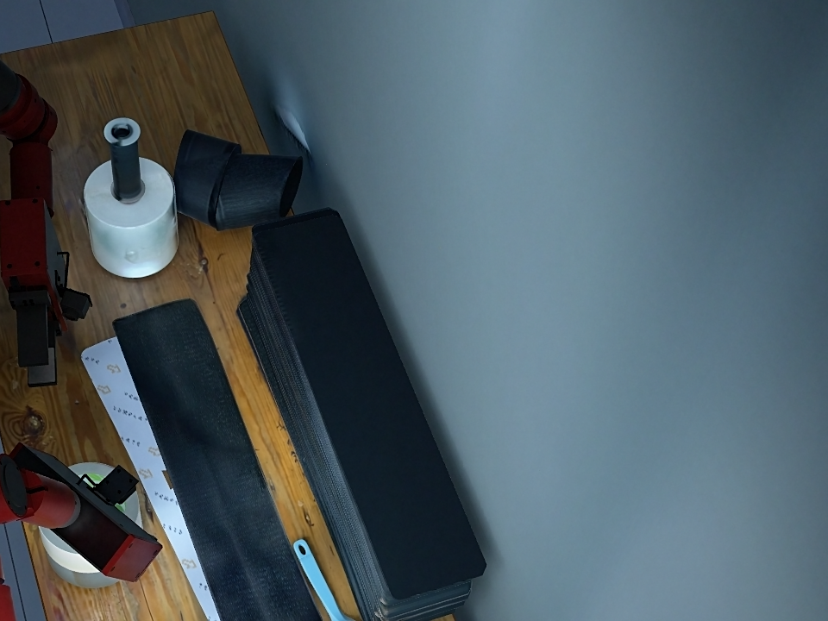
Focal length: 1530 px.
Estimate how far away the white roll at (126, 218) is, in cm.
179.1
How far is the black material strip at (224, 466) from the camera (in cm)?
171.7
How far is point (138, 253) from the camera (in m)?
1.804
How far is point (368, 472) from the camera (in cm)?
154.5
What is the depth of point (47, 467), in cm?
142.5
